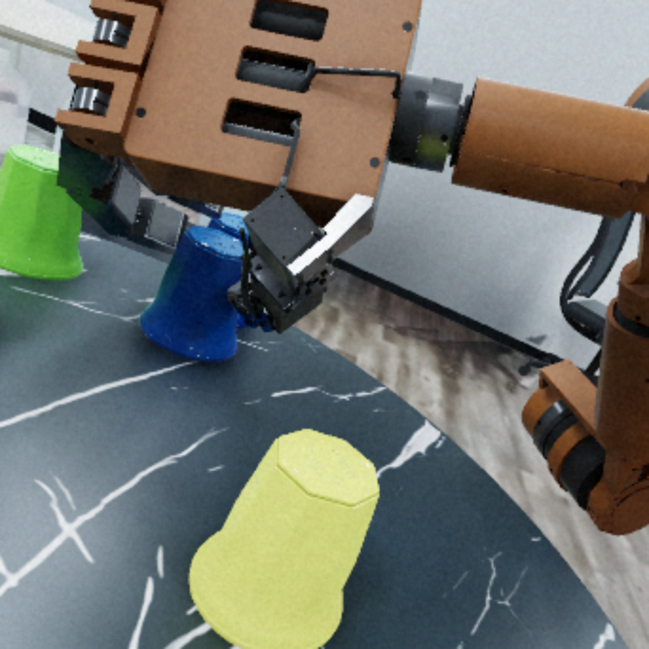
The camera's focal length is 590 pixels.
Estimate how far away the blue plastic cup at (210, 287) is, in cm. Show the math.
Actual size ≈ 9.4 cm
Edge pixels: (177, 354), (235, 239)
Size in the image = √((235 − 177)² + (354 − 239)²) = 129 px
Distance from the camera = focal length × actual size ÷ size in the image = 590 × 9.4 ÷ 129 = 43.0 cm
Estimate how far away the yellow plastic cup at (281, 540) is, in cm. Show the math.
Actual size ≈ 5.8 cm
Edge pixels: (226, 523), (354, 563)
Size in the image = √((354 − 226)² + (563 − 523)²) = 134 px
Distance from the camera = focal length × actual size ÷ size in the image = 590 × 5.8 ÷ 134 = 25.5 cm
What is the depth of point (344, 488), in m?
0.237
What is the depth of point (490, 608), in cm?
33.6
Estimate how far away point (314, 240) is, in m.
0.267
